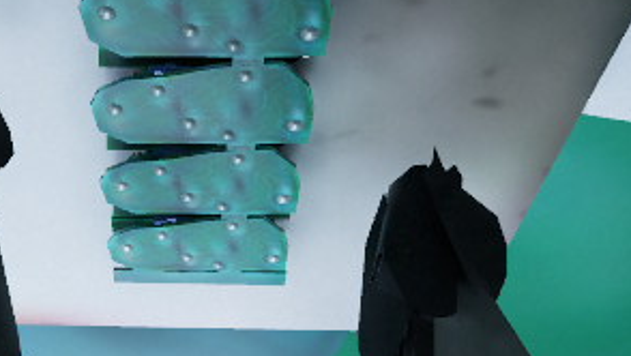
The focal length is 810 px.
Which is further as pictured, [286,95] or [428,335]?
[286,95]

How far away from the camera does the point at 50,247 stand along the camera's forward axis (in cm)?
18.3

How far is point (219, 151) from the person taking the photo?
0.15 metres

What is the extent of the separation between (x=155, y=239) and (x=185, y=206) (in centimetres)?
1.3

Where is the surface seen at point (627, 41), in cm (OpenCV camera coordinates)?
(24.1, -10.6, 67.3)

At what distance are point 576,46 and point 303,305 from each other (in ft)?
0.32

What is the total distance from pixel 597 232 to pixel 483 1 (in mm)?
1487

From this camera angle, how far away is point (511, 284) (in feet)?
5.45

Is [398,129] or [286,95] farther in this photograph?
[398,129]

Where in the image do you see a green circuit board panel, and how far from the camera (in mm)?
(254, 5), 122 mm

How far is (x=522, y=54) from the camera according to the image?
0.489 ft

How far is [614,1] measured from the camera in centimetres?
14.2

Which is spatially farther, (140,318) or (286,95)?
(140,318)

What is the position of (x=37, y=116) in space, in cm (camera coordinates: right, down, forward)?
(-5.3, -1.2, 15.0)

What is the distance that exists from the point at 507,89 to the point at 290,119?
0.138 ft

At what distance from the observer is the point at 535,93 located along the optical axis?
0.16 m

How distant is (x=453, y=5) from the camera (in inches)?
5.47

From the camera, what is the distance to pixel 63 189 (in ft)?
0.55
